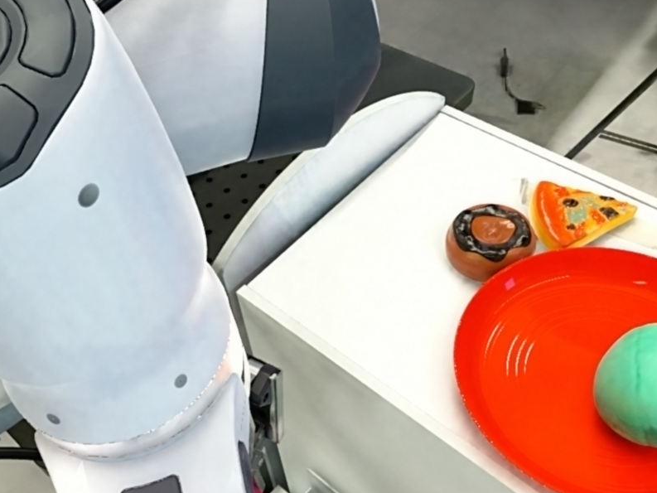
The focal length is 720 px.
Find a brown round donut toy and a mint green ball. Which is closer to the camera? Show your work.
Brown round donut toy: at (503, 244), depth: about 48.6 cm
Mint green ball: at (638, 377), depth: about 37.6 cm
Depths: 37.6 < 48.6
Closer: mint green ball
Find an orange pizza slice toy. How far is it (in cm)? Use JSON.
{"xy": [571, 210], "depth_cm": 50.8}
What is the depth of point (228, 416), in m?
0.259
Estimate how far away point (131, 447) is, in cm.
25.0
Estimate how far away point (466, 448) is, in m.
0.426
